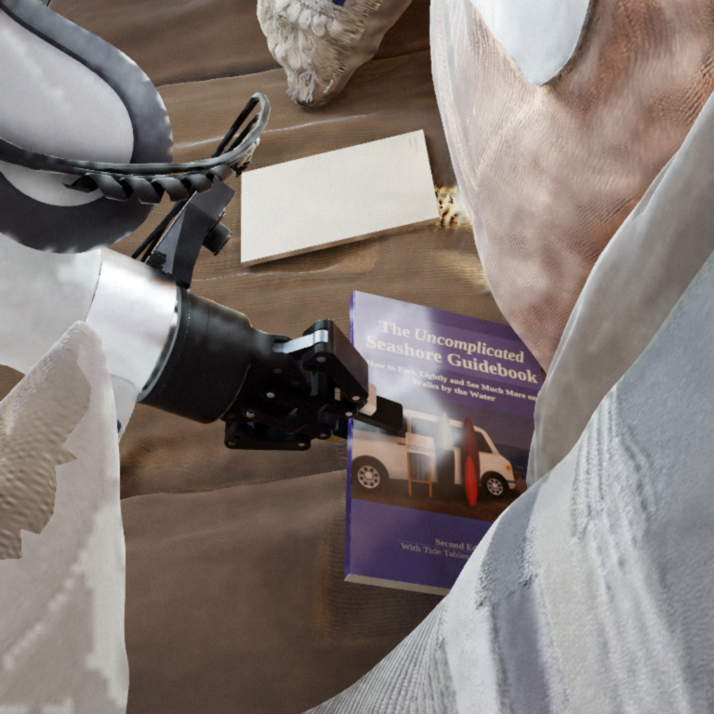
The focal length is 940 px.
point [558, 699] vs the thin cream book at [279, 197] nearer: point [558, 699]
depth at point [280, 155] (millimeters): 957
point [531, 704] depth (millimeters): 267
